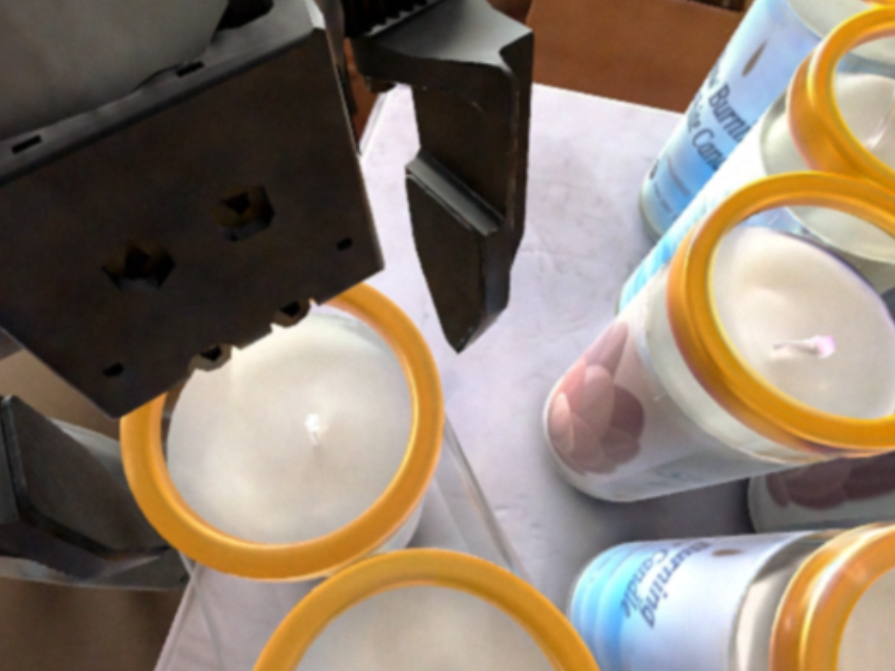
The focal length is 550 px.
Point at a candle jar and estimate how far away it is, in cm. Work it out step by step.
Pixel: (878, 338)
Edges: (734, 190), (787, 468)
Span in the image = sqrt((787 - 734)^2 + (468 - 190)^2) = 283 px
Real span ≈ 6.9 cm
Distance = focal length * real span / span in the image = 550 * 6.9 / 283 = 13.4 cm
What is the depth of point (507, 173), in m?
0.089
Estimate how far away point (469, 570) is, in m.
0.105
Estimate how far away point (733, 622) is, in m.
0.125
